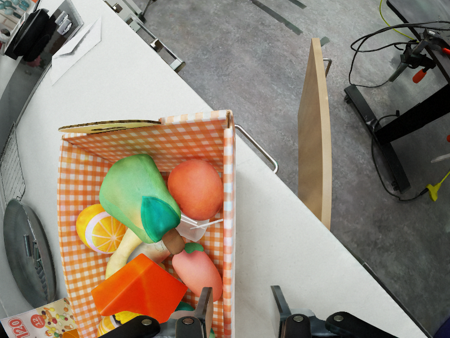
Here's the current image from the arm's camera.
From the fingertips, how far forward (along the gripper axis) is the green toy food at [138, 183], in millimetres? Digits only.
23
Give the along-axis distance from the fingertip plane to the orange angular block at [140, 286]. (in millimetres) Digits only.
23
How far is the cabinet door at [315, 144] from where the fingertips are, in millimetres? Digits only.
412
Should you shift left or right to be lined up with the orange angular block at [140, 286]?
left
Tell me whether the reddish-orange toy fruit at [192, 176] or the point at [54, 139] is closer to the end effector's fingertips.
reddish-orange toy fruit at [192, 176]
Does the TCP fall short of the point at [88, 77] after 190 millimetres along its heading? Answer yes or no.
No
